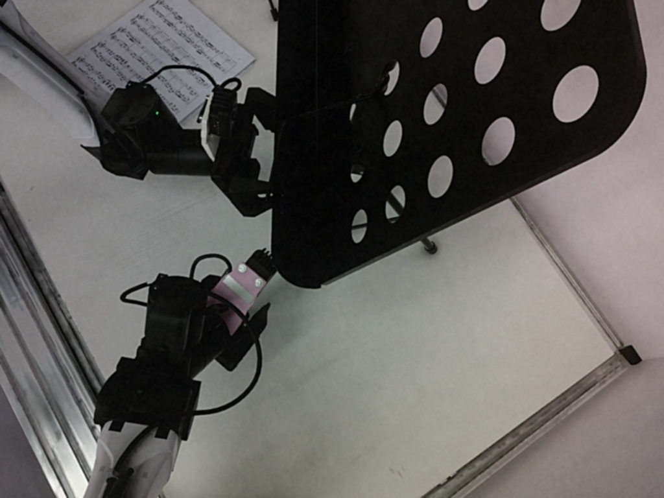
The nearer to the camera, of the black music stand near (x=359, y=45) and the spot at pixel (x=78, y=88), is the black music stand near (x=359, y=45).
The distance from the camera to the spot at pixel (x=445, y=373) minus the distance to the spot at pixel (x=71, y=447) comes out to 12.3 centimeters.
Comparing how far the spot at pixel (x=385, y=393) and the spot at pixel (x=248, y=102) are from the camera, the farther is the spot at pixel (x=385, y=393).
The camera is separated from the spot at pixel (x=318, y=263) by 41.3 centimeters.
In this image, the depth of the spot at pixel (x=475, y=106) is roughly 27.2 centimeters.
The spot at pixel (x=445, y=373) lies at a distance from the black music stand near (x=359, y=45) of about 59.7 centimeters.
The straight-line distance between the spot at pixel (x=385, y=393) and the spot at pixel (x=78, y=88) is 58.1 centimeters.
